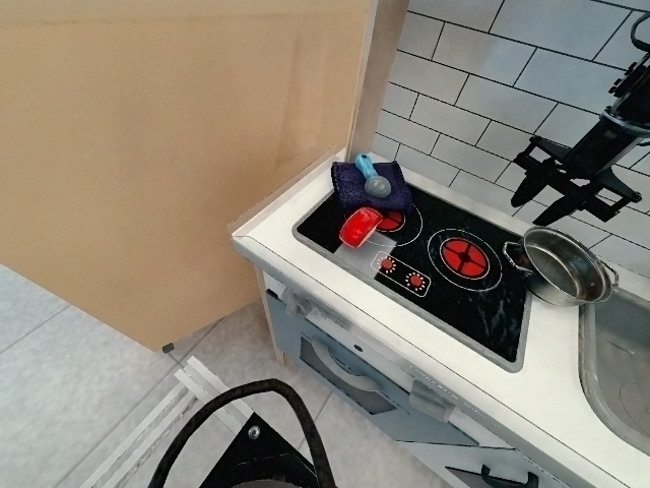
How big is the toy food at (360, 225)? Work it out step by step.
Physical size ≈ 5.6 cm
Edges: (344, 242), (376, 210)
Apparent size = √((376 − 344)² + (242 − 210)²) = 45 px
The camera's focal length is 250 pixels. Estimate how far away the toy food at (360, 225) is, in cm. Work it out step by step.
Distance from the camera = focal length × physical size / apparent size = 250 × 5.6 / 45 = 31.1 cm
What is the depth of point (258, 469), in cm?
17.6
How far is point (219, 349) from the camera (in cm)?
85.3
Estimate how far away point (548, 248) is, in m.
0.33
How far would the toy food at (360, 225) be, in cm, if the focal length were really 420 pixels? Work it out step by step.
Distance from the camera = focal length × physical size / apparent size = 420 × 5.6 / 45 = 52.3 cm
